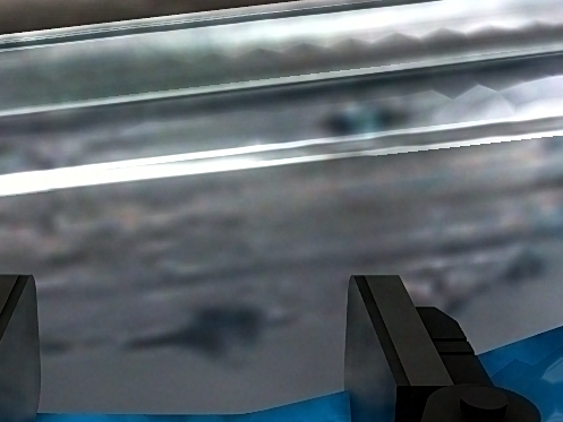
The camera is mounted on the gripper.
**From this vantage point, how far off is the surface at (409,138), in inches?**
7.8 inches

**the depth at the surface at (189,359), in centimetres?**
21.8 centimetres

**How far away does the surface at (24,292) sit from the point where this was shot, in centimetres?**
14.6 centimetres

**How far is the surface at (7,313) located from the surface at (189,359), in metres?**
0.084 metres

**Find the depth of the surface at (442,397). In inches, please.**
4.6 inches

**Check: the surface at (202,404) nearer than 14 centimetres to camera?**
no

